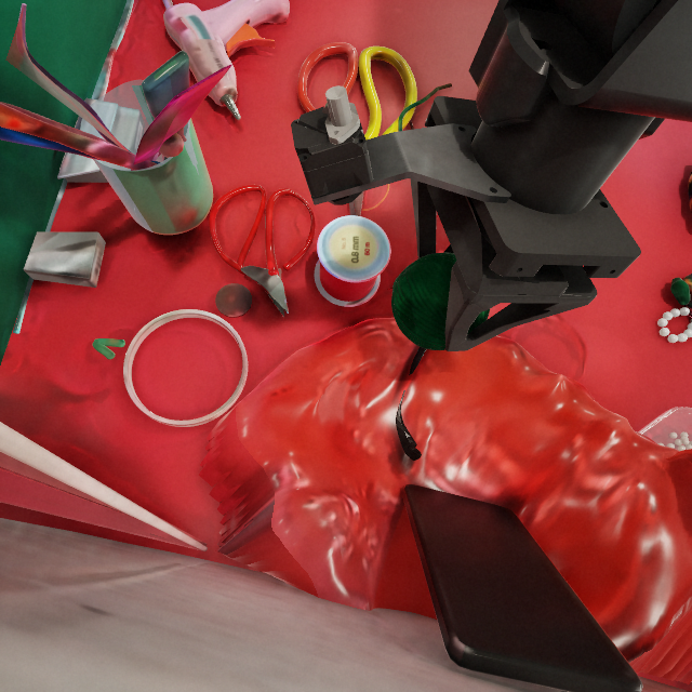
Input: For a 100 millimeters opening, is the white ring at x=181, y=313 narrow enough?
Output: Yep.
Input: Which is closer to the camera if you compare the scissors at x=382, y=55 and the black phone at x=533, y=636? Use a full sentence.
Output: Weighing the scissors at x=382, y=55 against the black phone at x=533, y=636 for camera distance, the nearer is the black phone.
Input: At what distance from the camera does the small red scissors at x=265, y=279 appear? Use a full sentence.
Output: The camera is separated from the small red scissors at x=265, y=279 by 387 millimeters.
